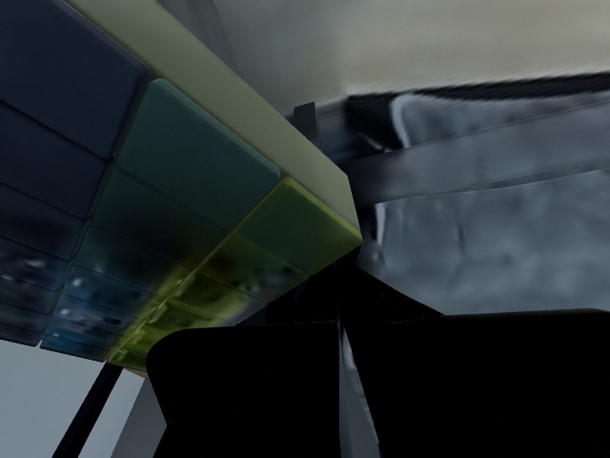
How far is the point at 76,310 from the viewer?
100 millimetres

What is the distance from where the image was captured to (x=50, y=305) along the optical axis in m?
0.10

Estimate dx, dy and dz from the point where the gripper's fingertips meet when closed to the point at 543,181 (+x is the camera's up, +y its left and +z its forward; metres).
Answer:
(0.069, -0.241, 0.147)

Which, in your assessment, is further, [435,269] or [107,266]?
[435,269]

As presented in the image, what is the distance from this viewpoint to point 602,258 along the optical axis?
0.19m

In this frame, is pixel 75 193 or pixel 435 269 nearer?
pixel 75 193

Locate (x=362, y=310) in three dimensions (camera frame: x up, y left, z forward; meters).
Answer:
(-0.023, -0.016, 0.069)

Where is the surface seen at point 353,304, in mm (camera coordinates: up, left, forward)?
(-24, -15, 78)

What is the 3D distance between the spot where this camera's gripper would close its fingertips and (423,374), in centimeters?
6.9

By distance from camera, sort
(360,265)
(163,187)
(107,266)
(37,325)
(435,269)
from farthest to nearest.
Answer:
(360,265), (435,269), (37,325), (107,266), (163,187)

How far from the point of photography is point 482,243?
0.23 metres

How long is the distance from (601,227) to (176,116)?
325 millimetres

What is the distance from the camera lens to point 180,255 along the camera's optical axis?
77mm

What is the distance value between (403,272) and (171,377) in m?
0.23

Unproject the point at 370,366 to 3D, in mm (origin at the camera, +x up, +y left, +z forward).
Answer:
(-38, -18, 67)

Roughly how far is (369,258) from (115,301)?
0.705 feet

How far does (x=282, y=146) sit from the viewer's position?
69 mm

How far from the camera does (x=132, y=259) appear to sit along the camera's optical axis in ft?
0.26

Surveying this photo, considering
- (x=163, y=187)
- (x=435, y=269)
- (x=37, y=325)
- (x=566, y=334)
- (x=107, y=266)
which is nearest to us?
(x=566, y=334)

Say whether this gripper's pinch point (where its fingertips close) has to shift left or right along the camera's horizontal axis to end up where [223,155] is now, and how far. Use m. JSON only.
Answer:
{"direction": "left", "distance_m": 0.031}

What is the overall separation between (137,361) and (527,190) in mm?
372

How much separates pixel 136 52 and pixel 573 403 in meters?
0.09

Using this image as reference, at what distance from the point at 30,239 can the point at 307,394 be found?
3.63 inches

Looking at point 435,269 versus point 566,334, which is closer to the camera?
point 566,334

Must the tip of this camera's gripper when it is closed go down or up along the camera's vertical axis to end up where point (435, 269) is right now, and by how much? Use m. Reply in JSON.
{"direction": "down", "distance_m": 0.020}

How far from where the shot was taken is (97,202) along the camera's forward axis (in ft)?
0.22

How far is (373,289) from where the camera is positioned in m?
0.07
